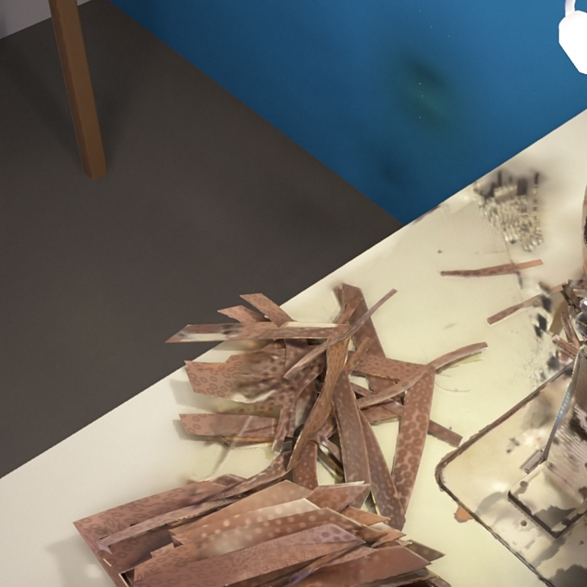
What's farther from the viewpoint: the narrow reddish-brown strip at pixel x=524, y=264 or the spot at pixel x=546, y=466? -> the narrow reddish-brown strip at pixel x=524, y=264
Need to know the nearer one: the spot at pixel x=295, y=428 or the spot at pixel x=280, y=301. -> the spot at pixel x=295, y=428
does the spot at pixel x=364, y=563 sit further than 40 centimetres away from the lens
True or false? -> true
